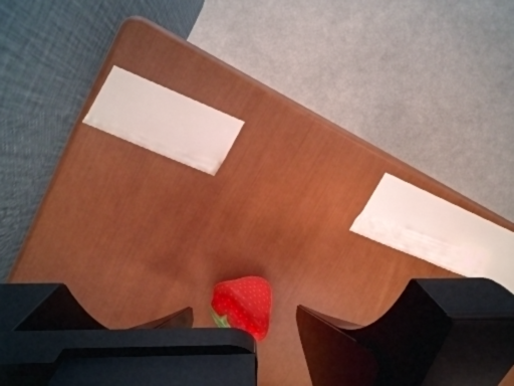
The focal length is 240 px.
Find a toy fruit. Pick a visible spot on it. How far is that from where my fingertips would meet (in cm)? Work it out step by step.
Where the fingertips would meet: at (245, 311), depth ≈ 15.1 cm
Toy fruit: at (230, 298), depth ≈ 13.9 cm
Forward = object depth − fingertip depth = 13.9 − 15.1 = -1.2 cm
Right of the fingertips ≈ -0.8 cm
Down from the fingertips ≈ -1.4 cm
Straight-line distance = √(forward² + right² + down²) = √((-1.2)² + (-0.8)² + (-1.4)²) = 2.0 cm
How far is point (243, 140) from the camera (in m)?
0.163
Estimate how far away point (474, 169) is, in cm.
87.1
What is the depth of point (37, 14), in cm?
11.3
